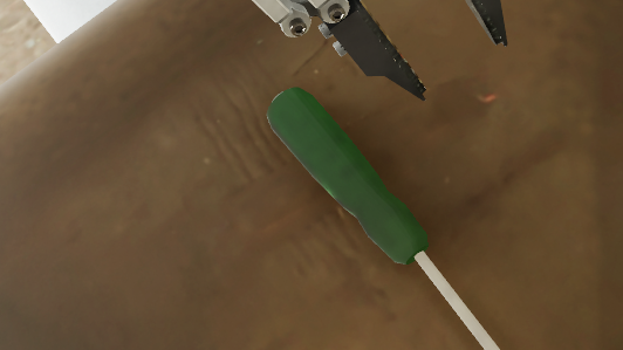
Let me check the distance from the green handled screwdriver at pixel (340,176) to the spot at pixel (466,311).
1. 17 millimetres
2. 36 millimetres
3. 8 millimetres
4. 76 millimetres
4
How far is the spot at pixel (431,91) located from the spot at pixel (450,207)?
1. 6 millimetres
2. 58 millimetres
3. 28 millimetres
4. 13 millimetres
2
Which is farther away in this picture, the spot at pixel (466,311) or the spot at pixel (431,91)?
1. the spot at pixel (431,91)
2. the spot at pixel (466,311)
1
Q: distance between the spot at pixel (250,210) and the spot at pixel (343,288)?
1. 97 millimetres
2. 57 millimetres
2
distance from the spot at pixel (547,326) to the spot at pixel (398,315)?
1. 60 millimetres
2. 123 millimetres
1
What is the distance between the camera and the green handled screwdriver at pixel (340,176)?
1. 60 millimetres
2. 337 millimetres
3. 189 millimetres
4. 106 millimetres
2
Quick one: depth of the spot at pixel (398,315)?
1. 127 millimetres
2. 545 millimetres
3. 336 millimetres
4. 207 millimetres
3
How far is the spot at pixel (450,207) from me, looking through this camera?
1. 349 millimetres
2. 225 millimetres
1
